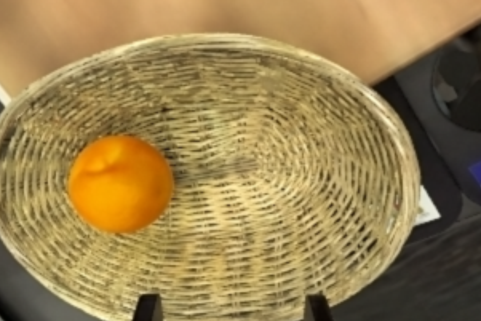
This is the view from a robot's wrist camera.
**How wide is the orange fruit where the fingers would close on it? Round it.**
About 6 cm.

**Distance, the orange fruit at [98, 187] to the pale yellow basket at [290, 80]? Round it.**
I'd say 11 cm.

